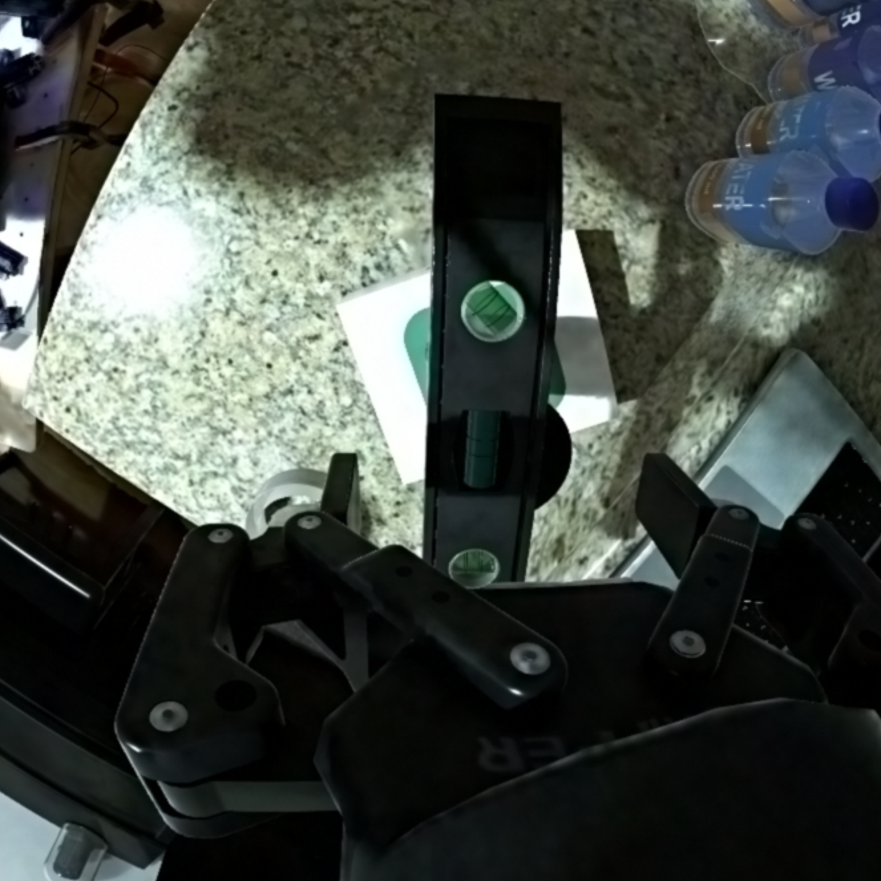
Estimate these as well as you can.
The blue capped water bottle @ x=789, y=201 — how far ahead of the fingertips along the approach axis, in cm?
~12.3cm
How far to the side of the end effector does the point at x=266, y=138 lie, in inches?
5.2in to the left
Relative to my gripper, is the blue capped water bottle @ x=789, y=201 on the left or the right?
right
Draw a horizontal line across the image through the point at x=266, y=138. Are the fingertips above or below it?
below
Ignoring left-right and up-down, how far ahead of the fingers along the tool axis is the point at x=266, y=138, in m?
~0.270m
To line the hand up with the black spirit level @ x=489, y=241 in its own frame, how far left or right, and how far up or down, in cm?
0.5cm to the left, then 6.8cm up
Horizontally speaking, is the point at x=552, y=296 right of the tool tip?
yes
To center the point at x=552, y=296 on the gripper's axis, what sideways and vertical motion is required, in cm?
1.5cm to the right, then 5.2cm up
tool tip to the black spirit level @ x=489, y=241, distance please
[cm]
~6.8cm
